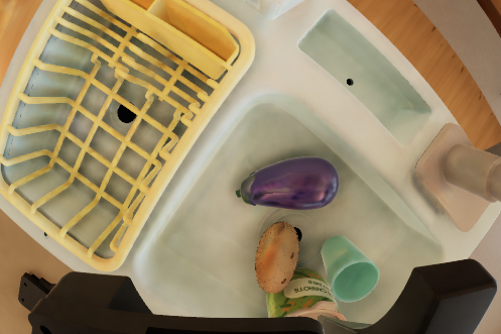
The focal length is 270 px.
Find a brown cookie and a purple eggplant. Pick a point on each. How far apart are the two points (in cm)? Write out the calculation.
Brown cookie: at (269, 258), depth ~ 19.5 cm
Purple eggplant: at (283, 180), depth ~ 18.6 cm
Offset across the image ~ 5.6 cm
Depth offset = 19.5 - 18.6 = 0.9 cm
Distance = sqrt(offset across the image**2 + depth offset**2) = sqrt(5.6**2 + 0.9**2) = 5.7 cm
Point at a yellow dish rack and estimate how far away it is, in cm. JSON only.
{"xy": [194, 24], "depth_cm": 13.4}
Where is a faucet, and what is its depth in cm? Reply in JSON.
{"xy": [445, 195], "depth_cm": 16.7}
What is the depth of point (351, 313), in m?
0.25
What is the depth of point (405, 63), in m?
0.14
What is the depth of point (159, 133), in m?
0.20
